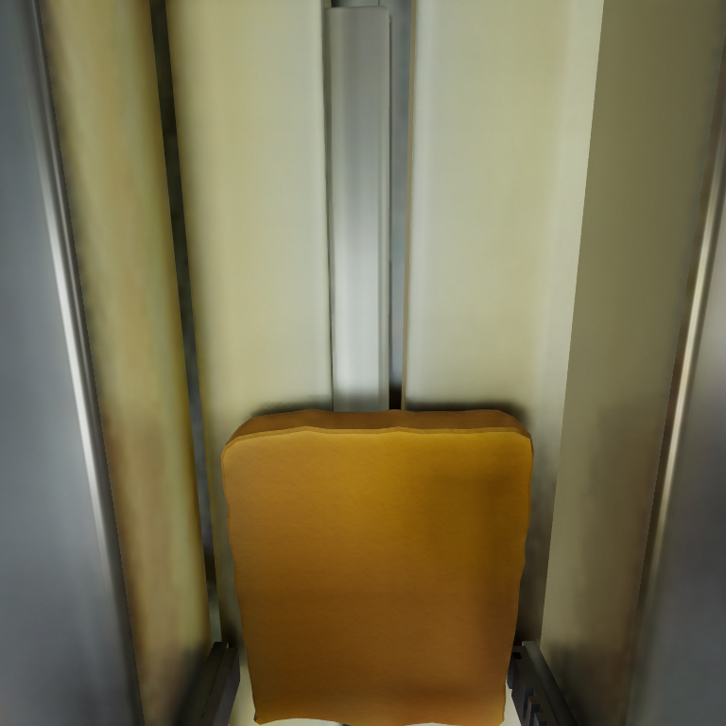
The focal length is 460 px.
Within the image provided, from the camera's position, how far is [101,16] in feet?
0.241

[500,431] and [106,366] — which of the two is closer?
[106,366]

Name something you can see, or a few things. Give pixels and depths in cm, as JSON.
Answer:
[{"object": "toast slice", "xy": [392, 598], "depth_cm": 10.7}]

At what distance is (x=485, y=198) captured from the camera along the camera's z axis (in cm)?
9.9

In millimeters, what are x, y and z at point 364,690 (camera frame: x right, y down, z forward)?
(0, 81, 113)

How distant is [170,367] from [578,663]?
0.371ft

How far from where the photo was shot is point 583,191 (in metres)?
0.099

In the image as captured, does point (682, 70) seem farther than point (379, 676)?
No

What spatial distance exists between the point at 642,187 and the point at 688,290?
0.071 ft

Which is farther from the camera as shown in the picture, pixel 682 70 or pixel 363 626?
pixel 363 626

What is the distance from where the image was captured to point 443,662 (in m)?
0.111

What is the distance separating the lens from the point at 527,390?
10.9cm

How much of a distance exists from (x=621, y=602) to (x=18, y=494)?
10.8cm

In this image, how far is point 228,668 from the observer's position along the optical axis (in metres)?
0.116

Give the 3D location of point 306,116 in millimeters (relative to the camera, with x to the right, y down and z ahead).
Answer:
(-12, -51, 95)

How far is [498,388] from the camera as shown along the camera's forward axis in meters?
0.109

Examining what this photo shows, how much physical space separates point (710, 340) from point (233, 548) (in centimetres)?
10.0

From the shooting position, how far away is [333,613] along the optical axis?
108 mm
